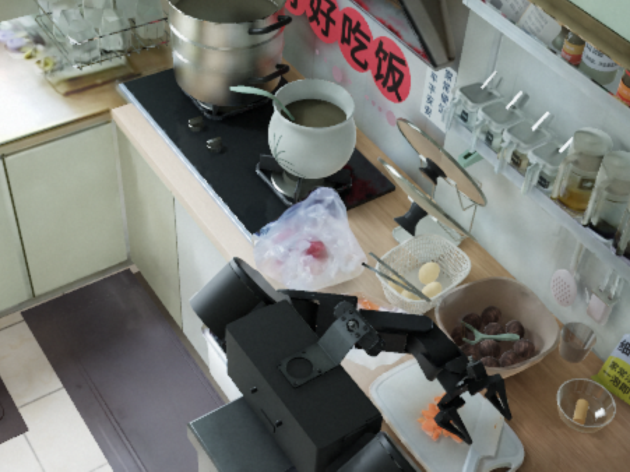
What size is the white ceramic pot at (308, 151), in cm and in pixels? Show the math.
Physical size ≈ 25.3 cm
Edges: (312, 79), (312, 178)
Size in the image = 178 − 79 = 99 px
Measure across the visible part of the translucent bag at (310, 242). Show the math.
Physical size ≈ 24.0 cm
Edges: (255, 266), (349, 226)
Size in the image = √((349 − 255)² + (266 − 226)²) = 102 px
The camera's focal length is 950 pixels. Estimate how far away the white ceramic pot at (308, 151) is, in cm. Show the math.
Depth = focal length × physical size / size in the image = 950 × 25.3 / 99 = 242.8 cm
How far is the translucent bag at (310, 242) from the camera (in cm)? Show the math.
Depth = focal length × physical size / size in the image = 950 × 24.0 / 102 = 223.5 cm
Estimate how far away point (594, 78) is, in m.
1.737
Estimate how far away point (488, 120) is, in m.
2.006
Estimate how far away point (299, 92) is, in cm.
239.6
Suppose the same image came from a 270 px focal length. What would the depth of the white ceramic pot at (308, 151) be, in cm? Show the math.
Depth = focal length × physical size / size in the image = 270 × 25.3 / 99 = 69.0 cm
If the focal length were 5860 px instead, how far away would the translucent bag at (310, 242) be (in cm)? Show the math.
Depth = focal length × physical size / size in the image = 5860 × 24.0 / 102 = 1378.8 cm
